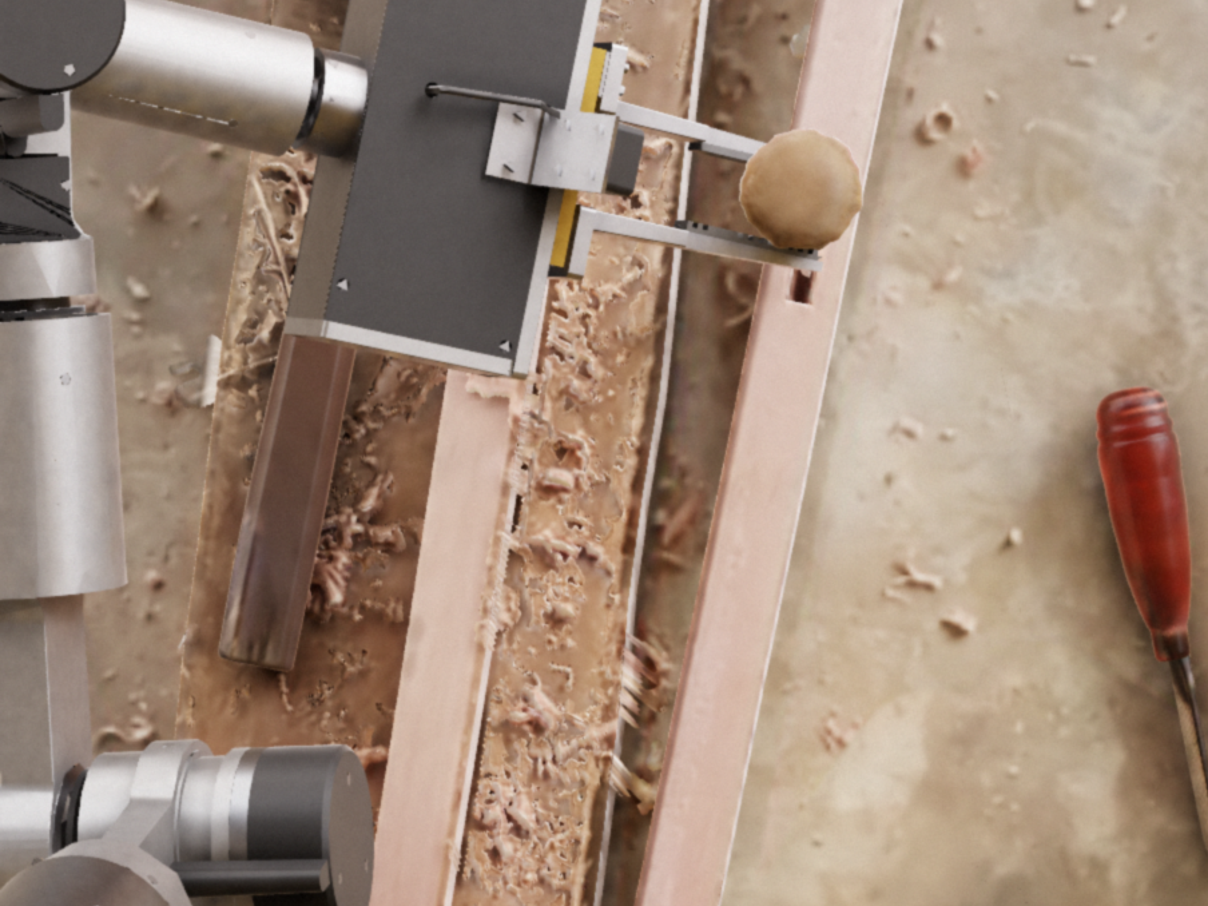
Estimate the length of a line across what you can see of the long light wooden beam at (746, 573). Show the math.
True size ≈ 3.3 cm
Endpoints: (702, 565), (785, 581)
Size in pixels = √((785 − 702)² + (581 − 565)²) = 85 px
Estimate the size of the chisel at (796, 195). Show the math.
True size ≈ 4.2 cm
Endpoints: (760, 232), (847, 145)
Size in pixels = √((847 − 760)² + (232 − 145)²) = 123 px
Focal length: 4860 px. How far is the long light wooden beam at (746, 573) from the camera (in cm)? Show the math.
Distance = focal length × true size / size in pixels = 4860 × 3.3 / 85 = 188.7 cm
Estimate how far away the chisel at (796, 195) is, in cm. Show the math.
Distance = focal length × true size / size in pixels = 4860 × 4.2 / 123 = 166.0 cm
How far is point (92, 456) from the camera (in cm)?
158.2
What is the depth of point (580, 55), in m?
1.691
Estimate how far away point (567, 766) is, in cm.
186.1
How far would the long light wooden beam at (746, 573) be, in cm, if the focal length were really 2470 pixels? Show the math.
Distance = focal length × true size / size in pixels = 2470 × 3.3 / 85 = 95.9 cm
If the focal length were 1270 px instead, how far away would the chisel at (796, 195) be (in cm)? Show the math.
Distance = focal length × true size / size in pixels = 1270 × 4.2 / 123 = 43.4 cm
